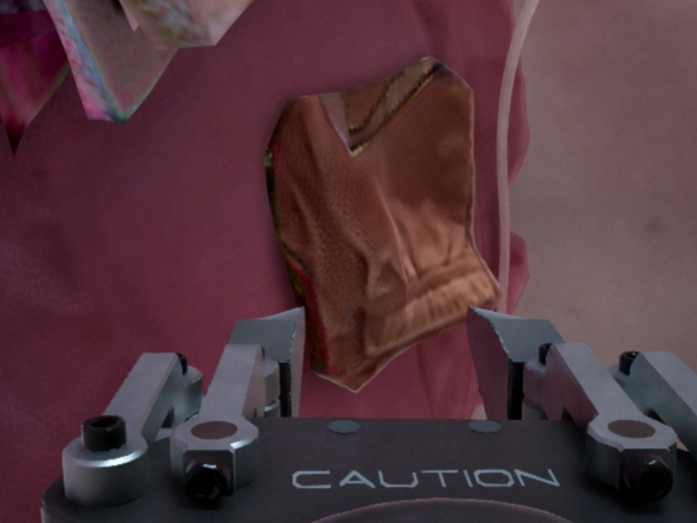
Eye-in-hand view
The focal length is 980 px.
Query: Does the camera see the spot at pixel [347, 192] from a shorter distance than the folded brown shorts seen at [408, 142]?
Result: Yes
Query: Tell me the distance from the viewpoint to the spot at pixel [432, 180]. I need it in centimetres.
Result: 49.2
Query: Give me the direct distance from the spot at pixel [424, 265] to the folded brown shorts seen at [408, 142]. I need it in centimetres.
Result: 5.9
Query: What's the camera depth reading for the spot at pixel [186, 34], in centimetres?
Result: 16.6
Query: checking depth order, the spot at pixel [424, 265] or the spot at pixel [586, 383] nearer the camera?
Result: spot at pixel [586, 383]
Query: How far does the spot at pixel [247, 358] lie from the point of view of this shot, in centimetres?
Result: 14.9
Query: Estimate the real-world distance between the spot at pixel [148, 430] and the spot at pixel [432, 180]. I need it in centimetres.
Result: 37.6
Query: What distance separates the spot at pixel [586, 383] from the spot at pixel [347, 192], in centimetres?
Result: 26.7
